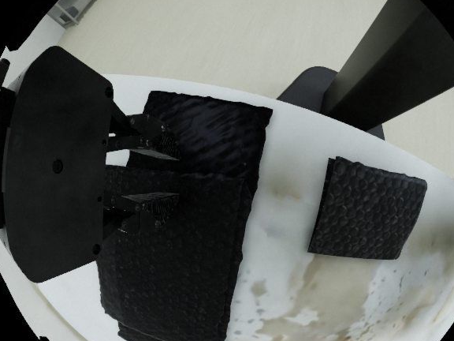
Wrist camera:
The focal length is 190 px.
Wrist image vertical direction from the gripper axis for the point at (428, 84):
up
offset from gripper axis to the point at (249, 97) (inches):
right by 3.3 / up by 3.5
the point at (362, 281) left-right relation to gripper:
right
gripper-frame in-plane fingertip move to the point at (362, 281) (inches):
right by 9.0 / down by 5.3
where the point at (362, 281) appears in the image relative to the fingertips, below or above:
below
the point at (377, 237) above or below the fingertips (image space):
below
